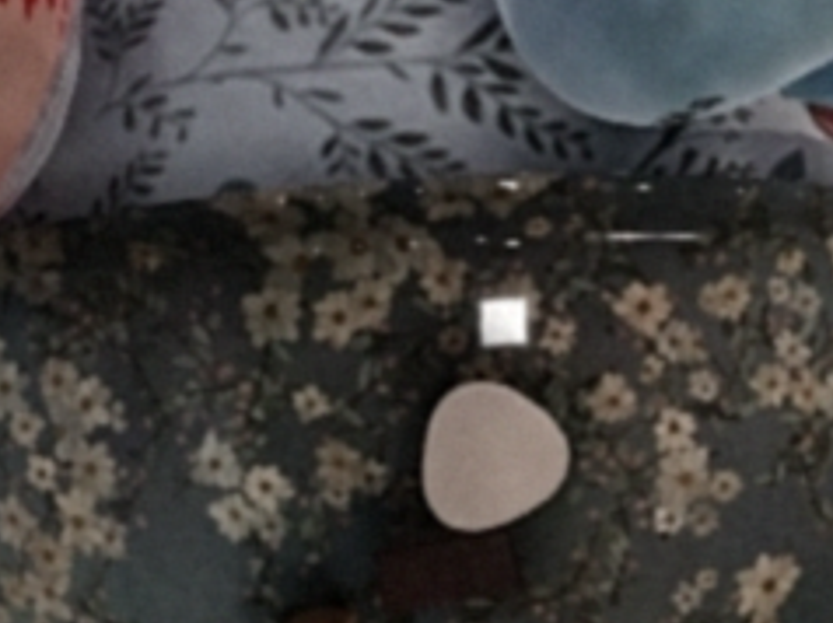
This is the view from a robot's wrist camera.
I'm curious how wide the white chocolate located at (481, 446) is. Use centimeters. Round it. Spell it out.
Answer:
Three centimetres
